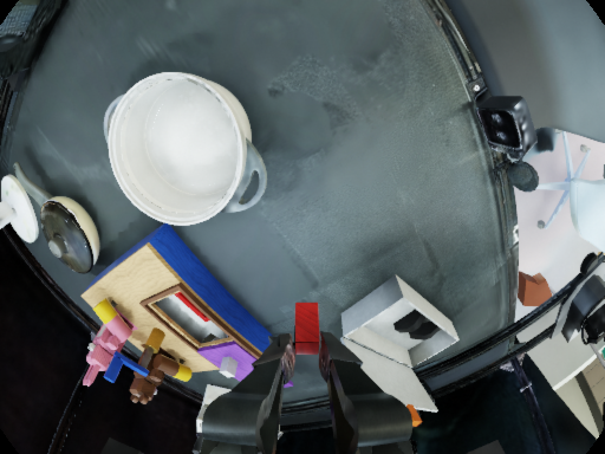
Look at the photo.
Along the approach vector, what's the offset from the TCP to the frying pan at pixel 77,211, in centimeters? 9.4 cm more.
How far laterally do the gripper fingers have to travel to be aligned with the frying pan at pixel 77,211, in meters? That's 0.277 m left.
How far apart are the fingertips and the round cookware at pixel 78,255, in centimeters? Estimated at 30.4 cm.
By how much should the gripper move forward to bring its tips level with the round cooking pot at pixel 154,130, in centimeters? The round cooking pot at pixel 154,130 is 8.9 cm ahead.
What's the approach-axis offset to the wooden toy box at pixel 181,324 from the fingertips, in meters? I'd say 0.148 m.
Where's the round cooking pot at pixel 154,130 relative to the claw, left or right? The round cooking pot at pixel 154,130? left.
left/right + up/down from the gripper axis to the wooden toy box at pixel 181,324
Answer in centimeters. Aligning the claw with the wooden toy box at pixel 181,324 in the gripper's own frame takes 17.9 cm left and 11.7 cm down.
